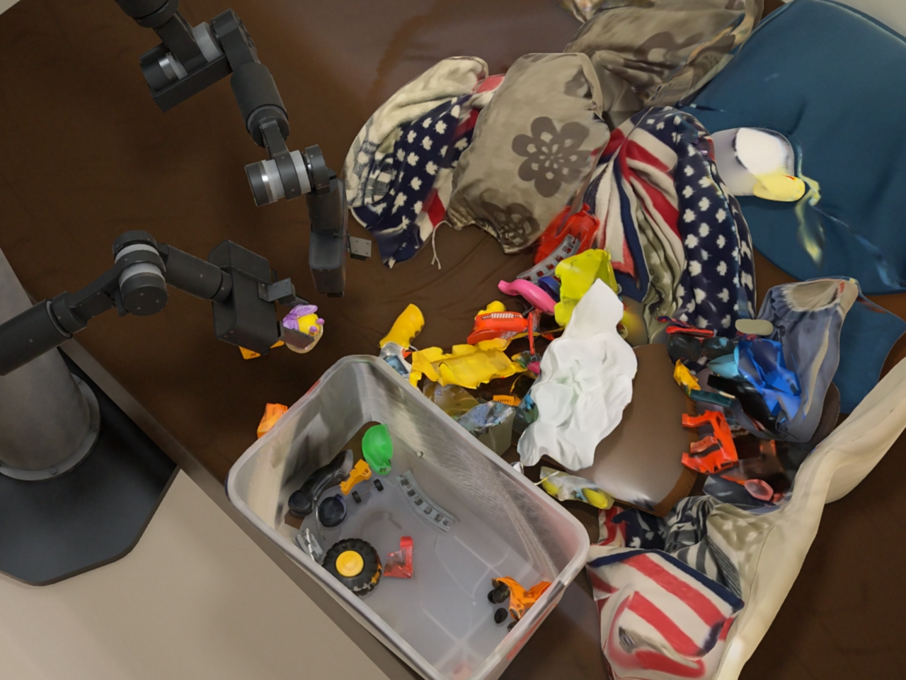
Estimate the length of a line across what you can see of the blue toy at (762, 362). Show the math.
Actual size ≈ 16.2 cm
Edge pixels: (742, 319), (790, 422)
Apparent size = sqrt((790 - 742)^2 + (422 - 319)^2) = 114 px
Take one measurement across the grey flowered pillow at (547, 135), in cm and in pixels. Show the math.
Actual size ≈ 51.5 cm
Edge pixels: (461, 228), (671, 3)
Apparent size = sqrt((671 - 461)^2 + (228 - 3)^2) = 308 px
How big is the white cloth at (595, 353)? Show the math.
Actual size ≈ 26.1 cm
Edge pixels: (557, 461), (616, 294)
Apparent size = sqrt((616 - 557)^2 + (461 - 294)^2) = 177 px
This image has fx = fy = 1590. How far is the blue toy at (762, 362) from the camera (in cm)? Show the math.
Distance = focal length * actual size / apparent size = 1590 * 16.2 / 114 = 225.9 cm
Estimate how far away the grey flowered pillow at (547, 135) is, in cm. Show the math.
Distance = focal length * actual size / apparent size = 1590 * 51.5 / 308 = 265.9 cm
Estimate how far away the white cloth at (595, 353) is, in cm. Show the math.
Distance = focal length * actual size / apparent size = 1590 * 26.1 / 177 = 234.5 cm
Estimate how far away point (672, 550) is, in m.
2.222
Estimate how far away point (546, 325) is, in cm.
244.1
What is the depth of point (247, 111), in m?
2.166
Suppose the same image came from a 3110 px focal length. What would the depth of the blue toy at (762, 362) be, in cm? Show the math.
Distance = focal length * actual size / apparent size = 3110 * 16.2 / 114 = 441.9 cm
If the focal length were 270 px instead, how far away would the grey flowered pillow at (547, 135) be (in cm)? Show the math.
Distance = focal length * actual size / apparent size = 270 * 51.5 / 308 = 45.1 cm
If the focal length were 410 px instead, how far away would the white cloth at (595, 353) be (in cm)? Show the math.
Distance = focal length * actual size / apparent size = 410 * 26.1 / 177 = 60.5 cm
